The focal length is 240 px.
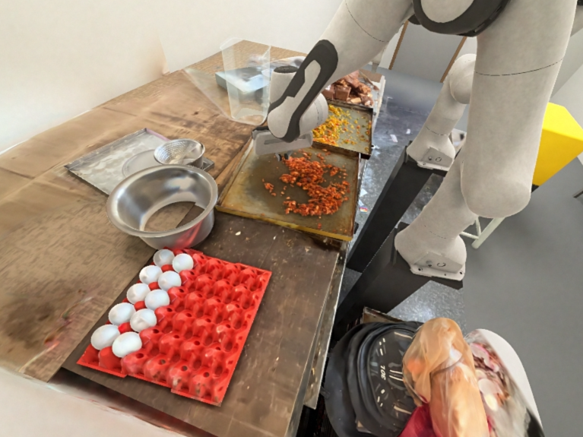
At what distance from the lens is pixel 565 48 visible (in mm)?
283

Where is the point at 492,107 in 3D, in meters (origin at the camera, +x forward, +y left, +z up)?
(0.348, -0.331, 0.182)

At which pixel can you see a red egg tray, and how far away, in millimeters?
(171, 359), 525 millimeters

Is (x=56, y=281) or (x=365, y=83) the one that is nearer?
(x=56, y=281)

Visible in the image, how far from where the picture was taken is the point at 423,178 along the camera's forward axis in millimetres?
1034

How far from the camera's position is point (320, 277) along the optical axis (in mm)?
663

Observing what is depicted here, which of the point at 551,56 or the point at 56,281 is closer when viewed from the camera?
the point at 551,56

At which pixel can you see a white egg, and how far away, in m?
[127,346], 0.490 m

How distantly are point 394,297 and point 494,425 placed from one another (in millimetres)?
417

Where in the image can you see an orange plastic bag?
(430, 349)

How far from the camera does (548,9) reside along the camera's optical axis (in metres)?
0.26

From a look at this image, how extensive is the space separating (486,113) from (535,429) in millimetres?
884

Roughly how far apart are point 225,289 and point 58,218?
0.54 m

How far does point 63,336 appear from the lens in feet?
1.81

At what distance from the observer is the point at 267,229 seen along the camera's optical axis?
0.74 meters

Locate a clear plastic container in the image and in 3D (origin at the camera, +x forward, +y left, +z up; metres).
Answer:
(241,70), at (0.910, 0.174, 0.558)

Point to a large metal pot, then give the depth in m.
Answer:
(131, 215), 0.678 m

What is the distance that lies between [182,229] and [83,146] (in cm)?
67.9

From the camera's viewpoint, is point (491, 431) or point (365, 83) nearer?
point (491, 431)

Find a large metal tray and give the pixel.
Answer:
(251, 179)

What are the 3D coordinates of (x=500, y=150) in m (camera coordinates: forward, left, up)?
(0.363, -0.360, 0.118)

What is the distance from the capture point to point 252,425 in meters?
0.47

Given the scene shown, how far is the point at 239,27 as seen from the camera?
1795 millimetres
